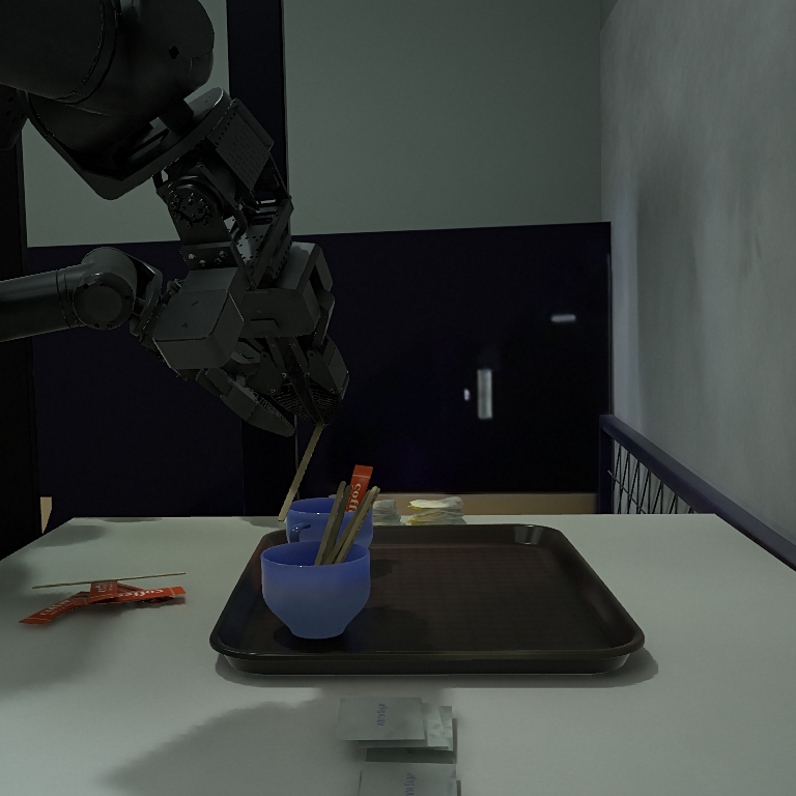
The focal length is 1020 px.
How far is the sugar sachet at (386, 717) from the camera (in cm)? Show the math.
Actual size ≈ 4.9 cm
Edges: (338, 717), (422, 717)
Size in the image = 422 - 338 = 84 px
Depth = focal length × actual size / size in the image = 1020 × 4.9 / 84 = 59.5 cm
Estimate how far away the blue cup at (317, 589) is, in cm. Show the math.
Actual size ≈ 8.3 cm
Edges: (262, 589), (369, 589)
Size in the image = 369 - 262 = 107 px
Depth = focal length × actual size / size in the image = 1020 × 8.3 / 107 = 79.1 cm
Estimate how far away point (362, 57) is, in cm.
249.2
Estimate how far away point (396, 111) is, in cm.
249.3
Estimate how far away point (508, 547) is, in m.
1.06
